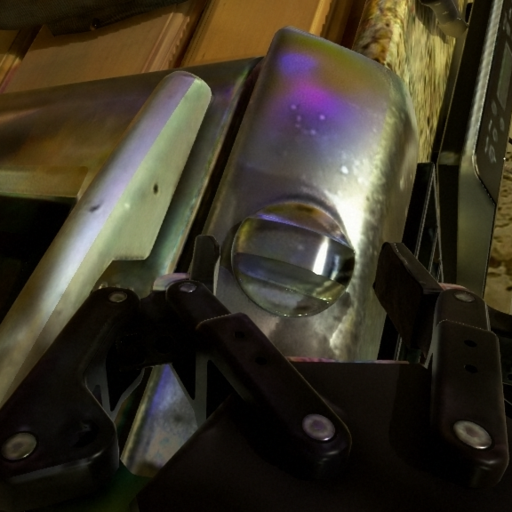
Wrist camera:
[request] how much further forward from the fingertips to point (154, 65)
Answer in m.
[reply] 0.297 metres
[request] The gripper tips — how far from point (443, 101)? Answer in m.
[reply] 0.399 metres
[request] Determine whether the gripper is lined up with point (154, 65) to a tolerance of 0.046 metres.
[reply] nope
[request] fingertips—point (250, 211) distance? Answer in m.
[reply] 0.030 metres
